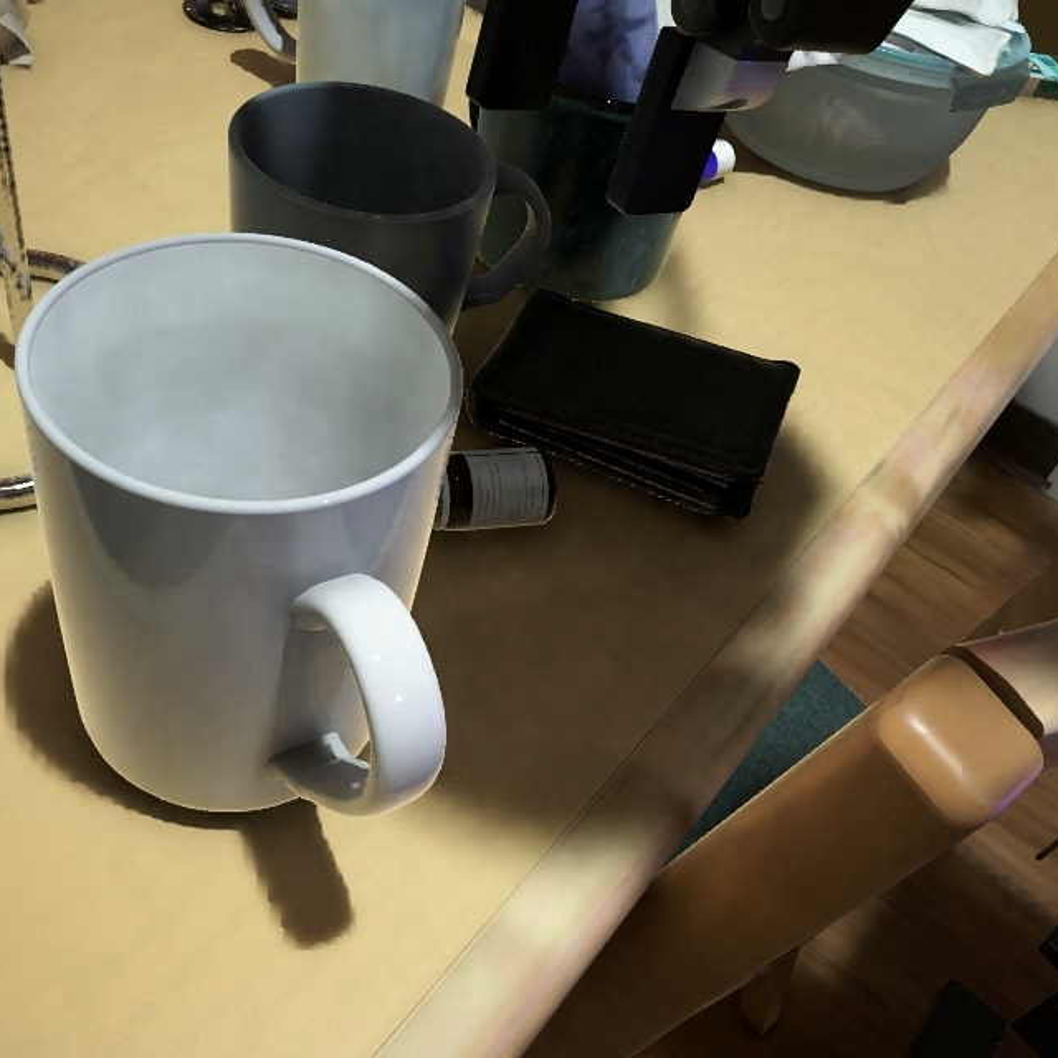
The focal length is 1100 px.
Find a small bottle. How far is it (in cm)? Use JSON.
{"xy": [509, 485], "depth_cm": 35.9}
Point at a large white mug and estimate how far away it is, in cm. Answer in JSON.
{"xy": [260, 609], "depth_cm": 21.7}
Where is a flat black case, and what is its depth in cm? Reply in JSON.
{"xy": [729, 390], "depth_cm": 40.3}
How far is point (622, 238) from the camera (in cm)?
46.1
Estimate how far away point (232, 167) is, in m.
0.350
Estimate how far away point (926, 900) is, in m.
1.207
